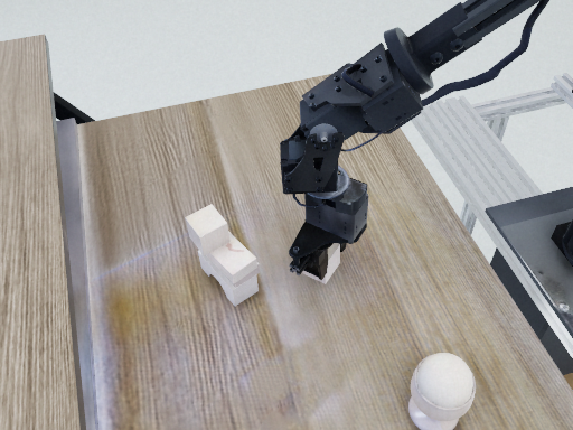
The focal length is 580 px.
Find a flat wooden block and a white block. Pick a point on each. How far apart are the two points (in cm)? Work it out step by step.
Flat wooden block: pixel (241, 258), depth ≈ 54.2 cm
White block: pixel (210, 225), depth ≈ 53.1 cm
Gap in the image plane ≈ 4.0 cm
Depth gap = 54.2 - 53.1 = 1.1 cm
Straight-line distance = √(gap in the image plane² + depth gap²) = √(4.0² + 1.1²) = 4.1 cm
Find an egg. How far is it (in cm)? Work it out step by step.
Location: (443, 384)
Edges: (417, 380), (473, 380)
Size in pixels = 473 - 417 = 56 px
Actual size ≈ 4.2 cm
Depth = focal length × actual size / size in pixels = 580 × 4.2 / 56 = 43.5 cm
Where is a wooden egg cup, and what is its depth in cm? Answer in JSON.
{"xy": [440, 419], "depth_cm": 45.6}
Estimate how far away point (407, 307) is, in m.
0.57
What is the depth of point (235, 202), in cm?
67.3
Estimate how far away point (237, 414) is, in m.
0.51
